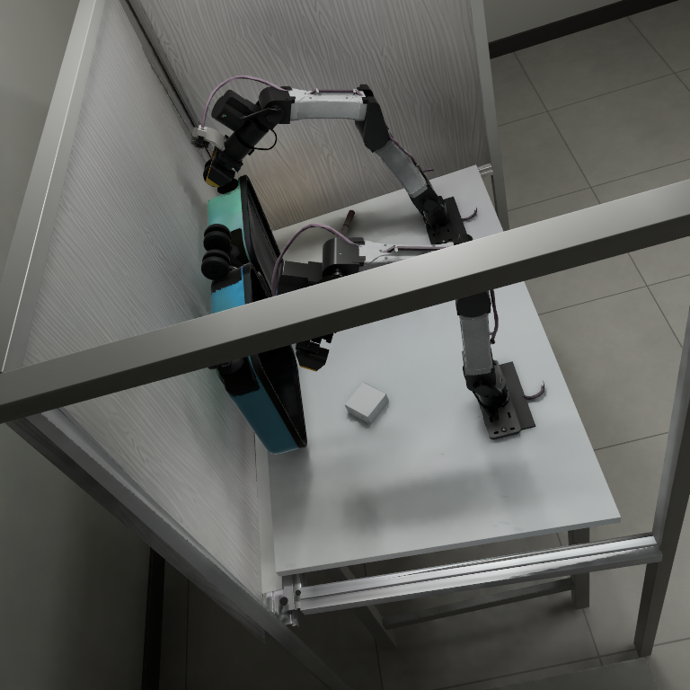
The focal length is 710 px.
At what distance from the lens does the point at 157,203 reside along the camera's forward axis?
1533mm

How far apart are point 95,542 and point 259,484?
675mm

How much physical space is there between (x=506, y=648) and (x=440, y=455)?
0.787 m

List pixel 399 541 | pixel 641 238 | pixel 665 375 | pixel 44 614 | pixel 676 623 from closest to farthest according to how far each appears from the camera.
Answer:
1. pixel 641 238
2. pixel 399 541
3. pixel 44 614
4. pixel 676 623
5. pixel 665 375

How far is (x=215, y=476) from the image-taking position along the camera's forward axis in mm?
1428

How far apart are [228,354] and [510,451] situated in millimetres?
908

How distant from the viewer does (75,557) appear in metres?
1.933

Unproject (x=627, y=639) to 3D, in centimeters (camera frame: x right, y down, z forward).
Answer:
(76.4, 79.6, 190.7)

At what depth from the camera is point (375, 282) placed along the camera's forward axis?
0.740 metres

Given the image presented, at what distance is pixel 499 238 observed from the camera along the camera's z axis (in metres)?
0.732

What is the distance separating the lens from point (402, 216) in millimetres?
2045

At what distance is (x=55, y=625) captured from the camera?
176.7cm

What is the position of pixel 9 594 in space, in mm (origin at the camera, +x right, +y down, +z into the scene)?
(-777, 577, 1633)

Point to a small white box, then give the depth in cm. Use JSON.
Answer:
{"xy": [363, 404], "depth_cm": 163.0}

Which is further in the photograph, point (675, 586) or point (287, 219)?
point (287, 219)

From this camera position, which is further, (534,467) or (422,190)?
(422,190)

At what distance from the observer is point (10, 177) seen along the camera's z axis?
6.959 feet

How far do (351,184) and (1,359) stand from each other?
1.483 metres
